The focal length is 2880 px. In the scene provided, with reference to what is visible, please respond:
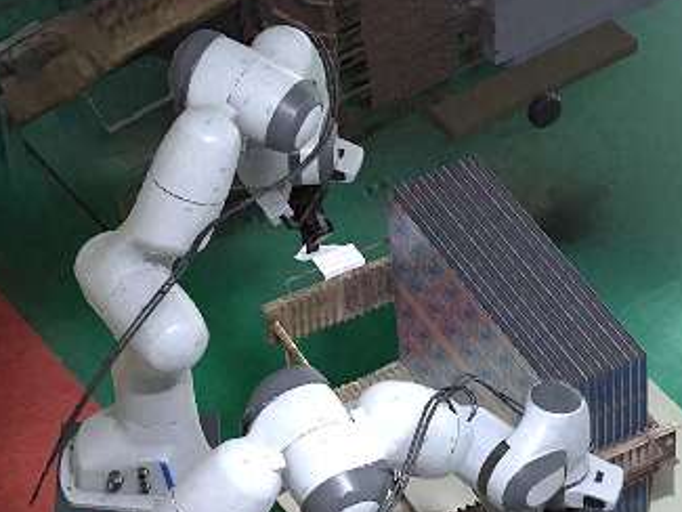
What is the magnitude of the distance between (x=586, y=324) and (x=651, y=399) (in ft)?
1.48

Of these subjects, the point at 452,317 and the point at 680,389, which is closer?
the point at 452,317

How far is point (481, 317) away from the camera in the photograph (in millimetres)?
4139

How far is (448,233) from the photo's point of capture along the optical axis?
426.6cm

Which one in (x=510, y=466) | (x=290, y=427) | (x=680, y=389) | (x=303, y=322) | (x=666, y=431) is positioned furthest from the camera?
(x=680, y=389)

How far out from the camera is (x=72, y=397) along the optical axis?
5.69 m

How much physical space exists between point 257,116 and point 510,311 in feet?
1.78

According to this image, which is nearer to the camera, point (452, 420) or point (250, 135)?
point (452, 420)

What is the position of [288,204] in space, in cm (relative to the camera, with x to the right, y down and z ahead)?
(-8.2, -8.0, 449.9)

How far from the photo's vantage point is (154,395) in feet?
13.11

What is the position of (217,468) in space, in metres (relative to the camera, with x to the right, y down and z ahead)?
(-0.146, 0.251, 3.387)

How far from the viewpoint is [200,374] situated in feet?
18.78

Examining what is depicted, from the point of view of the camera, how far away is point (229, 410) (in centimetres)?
564.9

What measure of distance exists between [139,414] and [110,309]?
0.627 feet

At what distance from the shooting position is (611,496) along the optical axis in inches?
150.03

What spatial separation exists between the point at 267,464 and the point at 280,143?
23.32 inches

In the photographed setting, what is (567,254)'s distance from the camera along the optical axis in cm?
591.5
